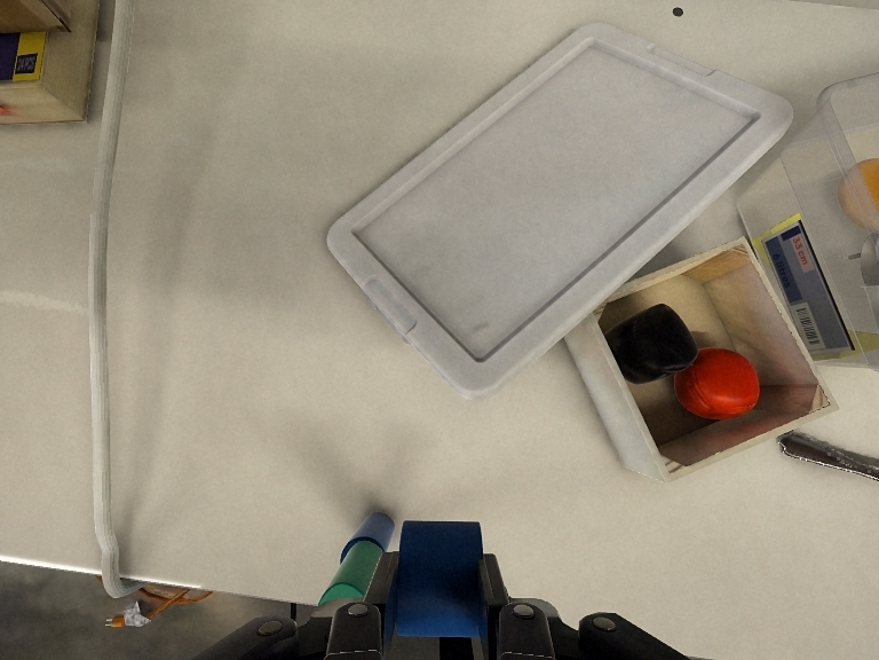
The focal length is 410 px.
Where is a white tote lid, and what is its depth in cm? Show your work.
Pixel: (480, 236)
Edges: (392, 328), (698, 63)
Size in the image = sqrt((698 - 392)^2 + (328 - 63)^2) = 405 px
Actual size ≈ 33.3 cm
Depth = focal length * actual size / size in the image = 410 * 33.3 / 405 = 33.7 cm
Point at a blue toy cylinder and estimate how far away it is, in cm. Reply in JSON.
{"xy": [378, 532], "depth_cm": 28.2}
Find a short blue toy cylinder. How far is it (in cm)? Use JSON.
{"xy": [446, 612], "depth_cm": 13.3}
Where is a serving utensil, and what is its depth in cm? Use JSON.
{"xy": [839, 461], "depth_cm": 32.0}
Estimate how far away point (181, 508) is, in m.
0.328
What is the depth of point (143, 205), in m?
0.371
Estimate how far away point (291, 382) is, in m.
0.345
